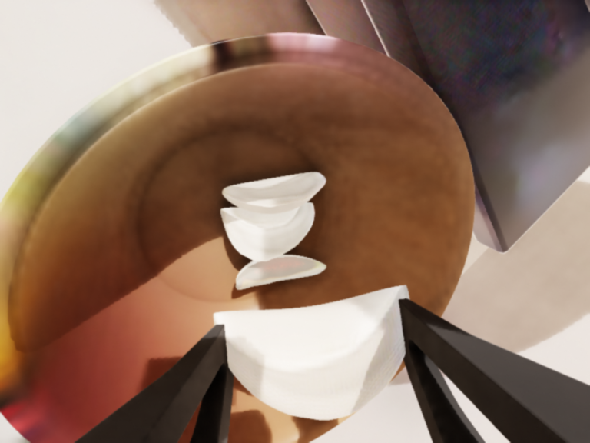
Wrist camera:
Estimate, in the real 3D scene, the distance from the spot at column 246, row 176 to the raw dumpling located at column 331, row 357.

12.4 cm

From where this photo was taken, how far away is the raw dumpling located at column 331, row 357?

10.2 cm

Report the depth value at the spot at column 78, row 170.

9.8 cm

Is the spot at column 582, row 135 nearer than 30 cm to the camera or not? (yes/no)

yes

Measure how far the spot at column 42, row 434 and the spot at column 192, row 131 are from each other.

14.0 cm

Say how far the spot at column 504, row 191 is from the spot at column 372, row 338.

13.3 cm

I want to know how far the spot at column 372, row 338 is from the camera.

10.2 cm

